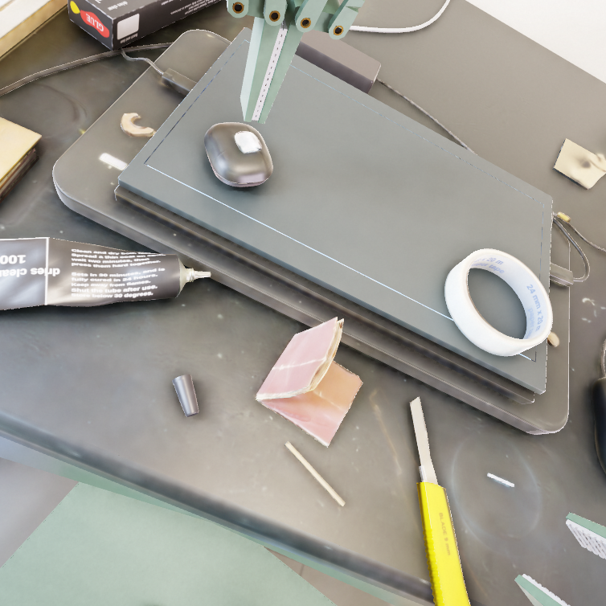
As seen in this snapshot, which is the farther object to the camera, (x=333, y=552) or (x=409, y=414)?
(x=409, y=414)

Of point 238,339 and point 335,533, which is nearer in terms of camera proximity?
point 335,533

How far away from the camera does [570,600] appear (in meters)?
0.348

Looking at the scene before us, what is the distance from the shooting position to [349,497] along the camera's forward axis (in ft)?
1.076

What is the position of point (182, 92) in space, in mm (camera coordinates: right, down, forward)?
(-108, -188, 413)

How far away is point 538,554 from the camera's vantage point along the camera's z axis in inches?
14.03

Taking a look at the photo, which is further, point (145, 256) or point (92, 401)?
point (145, 256)

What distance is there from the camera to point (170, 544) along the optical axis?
2.177 feet

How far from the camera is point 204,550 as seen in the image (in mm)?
674

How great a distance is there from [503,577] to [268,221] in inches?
12.42

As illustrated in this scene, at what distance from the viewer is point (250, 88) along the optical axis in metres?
0.293

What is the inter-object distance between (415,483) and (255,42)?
320mm

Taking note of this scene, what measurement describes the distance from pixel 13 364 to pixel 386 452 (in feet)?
0.871

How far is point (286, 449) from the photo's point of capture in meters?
0.328

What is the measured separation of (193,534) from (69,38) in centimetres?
64.0

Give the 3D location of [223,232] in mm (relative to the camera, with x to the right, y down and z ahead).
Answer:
(-58, -51, 337)

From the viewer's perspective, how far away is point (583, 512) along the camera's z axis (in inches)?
15.24
